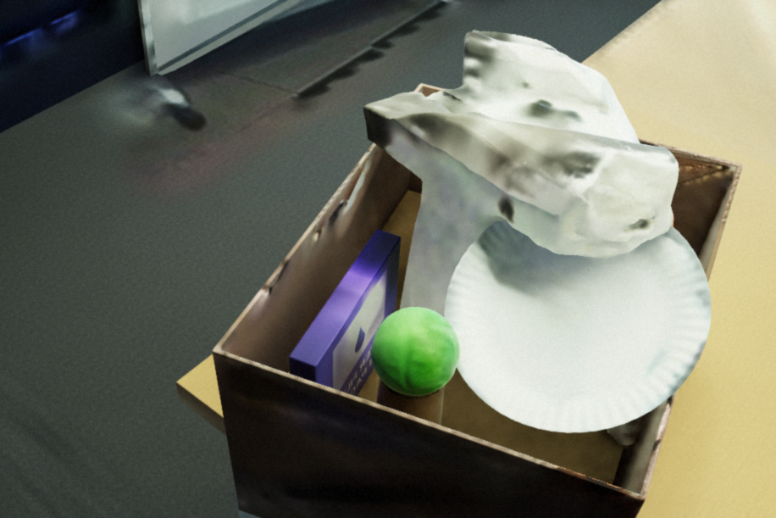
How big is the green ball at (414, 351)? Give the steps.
True size ≈ 7.7 cm
Edge pixels: (384, 383), (446, 320)
Apparent size = √((446 - 384)² + (383 - 320)²) = 88 px
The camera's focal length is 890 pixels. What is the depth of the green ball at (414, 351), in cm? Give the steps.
Depth = focal length × true size / apparent size = 890 × 7.7 / 88 = 77.9 cm
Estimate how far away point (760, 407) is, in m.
1.076
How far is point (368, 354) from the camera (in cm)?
92.0
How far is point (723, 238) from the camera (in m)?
1.281
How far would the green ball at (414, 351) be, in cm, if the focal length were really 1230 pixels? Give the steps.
Depth = focal length × true size / apparent size = 1230 × 7.7 / 88 = 107.6 cm
